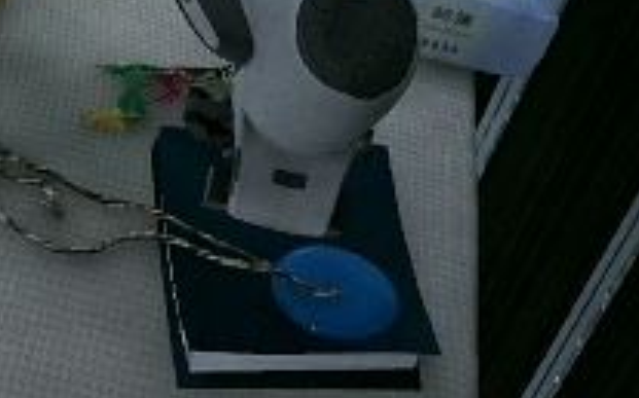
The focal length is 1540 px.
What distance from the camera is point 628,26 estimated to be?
1.87 metres

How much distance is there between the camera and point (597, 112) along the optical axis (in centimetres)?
189.7

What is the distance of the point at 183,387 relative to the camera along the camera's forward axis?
3.665 ft

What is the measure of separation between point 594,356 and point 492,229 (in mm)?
555

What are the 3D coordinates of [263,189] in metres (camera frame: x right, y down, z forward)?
(-0.035, -0.006, 0.959)

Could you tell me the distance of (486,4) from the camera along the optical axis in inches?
58.69

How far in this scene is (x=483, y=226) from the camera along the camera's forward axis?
2.27m

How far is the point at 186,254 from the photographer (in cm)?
120.6

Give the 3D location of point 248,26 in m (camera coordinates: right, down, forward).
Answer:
(-0.040, -0.098, 0.867)

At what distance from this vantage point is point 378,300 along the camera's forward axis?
3.969 ft

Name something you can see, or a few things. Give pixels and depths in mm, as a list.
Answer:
- blue disc [350, 310]: 1192 mm
- feathered shuttlecock toy [165, 75]: 1360 mm

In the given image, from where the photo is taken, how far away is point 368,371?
118.5 cm

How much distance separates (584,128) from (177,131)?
0.76 meters
